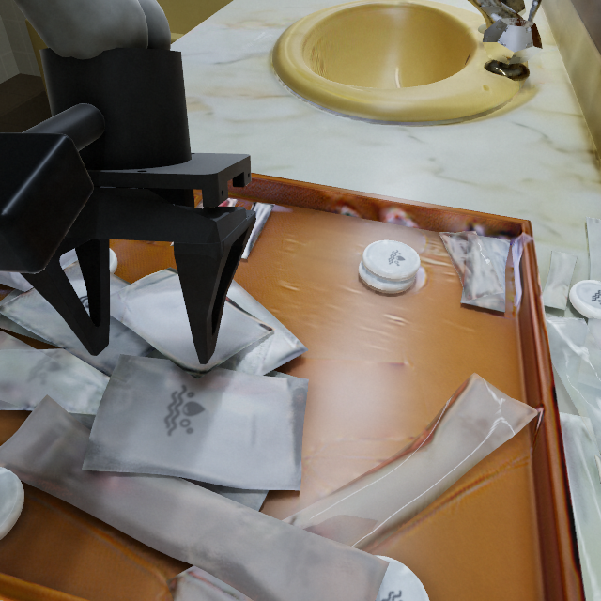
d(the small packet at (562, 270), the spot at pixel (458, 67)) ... 0.565 meters
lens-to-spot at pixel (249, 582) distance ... 0.211 meters
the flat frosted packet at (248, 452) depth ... 0.264 meters
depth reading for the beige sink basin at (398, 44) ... 0.965 meters
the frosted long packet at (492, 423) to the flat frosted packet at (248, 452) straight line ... 0.136 meters
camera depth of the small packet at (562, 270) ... 0.398 meters
